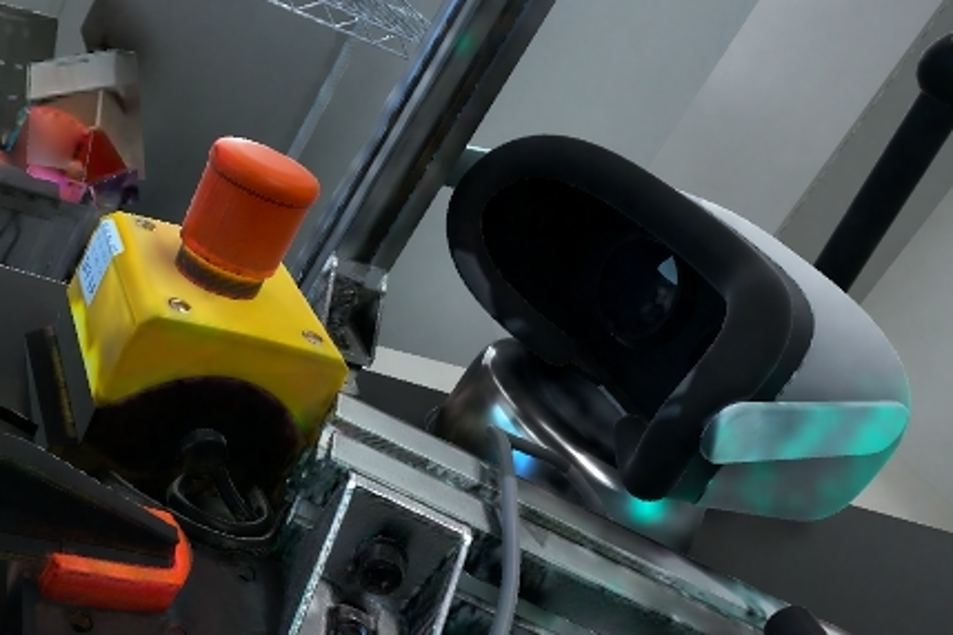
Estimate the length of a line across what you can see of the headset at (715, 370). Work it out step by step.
Physical size ≈ 18.8 cm
Edges: (493, 148), (848, 503)
Size in pixels = √((848 − 493)² + (503 − 148)²) = 502 px
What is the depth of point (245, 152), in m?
0.315
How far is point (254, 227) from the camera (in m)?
0.311
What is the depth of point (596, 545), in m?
0.320
